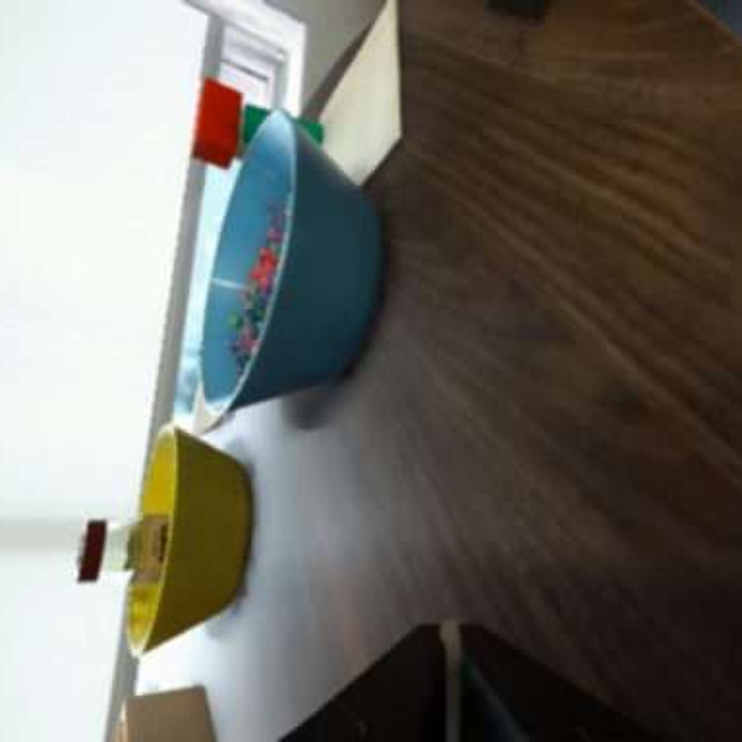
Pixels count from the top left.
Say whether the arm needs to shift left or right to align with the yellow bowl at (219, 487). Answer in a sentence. To grasp the yellow bowl at (219, 487), the jaws have to slide left.
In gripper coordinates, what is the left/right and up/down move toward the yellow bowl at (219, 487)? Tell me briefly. Shift 15.6cm left and 2.7cm down.
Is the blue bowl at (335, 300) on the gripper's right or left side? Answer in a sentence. From the hand's current position, the blue bowl at (335, 300) is to the left.
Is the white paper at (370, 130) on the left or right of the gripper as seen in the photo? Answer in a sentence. To grasp the white paper at (370, 130), the jaws have to slide left.
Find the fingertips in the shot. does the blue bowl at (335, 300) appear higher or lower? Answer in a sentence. In the shot, the blue bowl at (335, 300) appears higher than the fingertips.
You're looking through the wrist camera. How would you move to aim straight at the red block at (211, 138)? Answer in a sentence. The end effector points straight at the red block at (211, 138) after shifting 16.6cm left and 24.1cm up.
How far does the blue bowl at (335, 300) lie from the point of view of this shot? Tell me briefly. The blue bowl at (335, 300) is at a depth of 25.8cm.
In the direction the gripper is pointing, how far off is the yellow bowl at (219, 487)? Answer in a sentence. The approach-axis offset between the TCP and the yellow bowl at (219, 487) is 30.4cm.
